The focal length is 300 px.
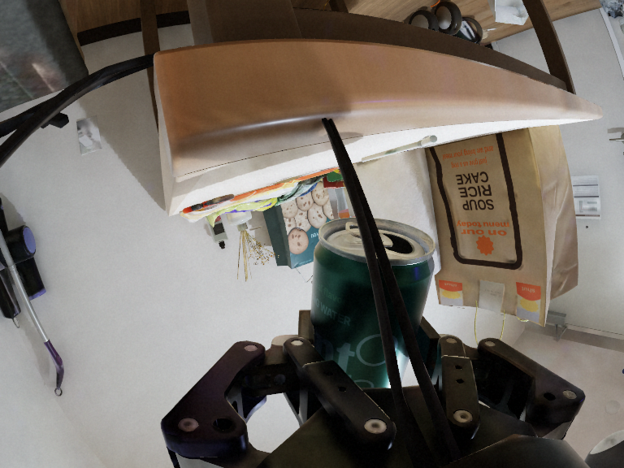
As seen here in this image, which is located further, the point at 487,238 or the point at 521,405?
the point at 487,238

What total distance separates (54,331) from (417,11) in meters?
2.104

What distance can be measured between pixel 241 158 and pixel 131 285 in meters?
0.942

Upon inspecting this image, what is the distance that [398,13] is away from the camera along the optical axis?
1.227 m

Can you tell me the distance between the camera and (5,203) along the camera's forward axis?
598 mm

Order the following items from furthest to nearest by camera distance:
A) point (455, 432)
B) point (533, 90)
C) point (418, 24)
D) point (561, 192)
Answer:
1. point (418, 24)
2. point (561, 192)
3. point (533, 90)
4. point (455, 432)

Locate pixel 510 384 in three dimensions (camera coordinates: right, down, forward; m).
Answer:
(0.081, 0.061, 0.092)

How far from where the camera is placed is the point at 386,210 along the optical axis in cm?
61.5

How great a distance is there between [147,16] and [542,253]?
47.94 inches

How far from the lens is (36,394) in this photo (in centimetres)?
57.4

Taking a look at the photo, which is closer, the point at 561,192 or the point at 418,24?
the point at 561,192

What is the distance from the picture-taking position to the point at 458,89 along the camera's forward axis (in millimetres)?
112

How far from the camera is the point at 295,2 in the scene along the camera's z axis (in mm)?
1002

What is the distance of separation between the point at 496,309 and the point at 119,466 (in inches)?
56.08

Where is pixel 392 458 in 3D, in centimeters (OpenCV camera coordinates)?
(2.0, 5.6, 5.8)

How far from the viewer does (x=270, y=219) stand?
3.147ft

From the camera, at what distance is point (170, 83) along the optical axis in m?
0.061
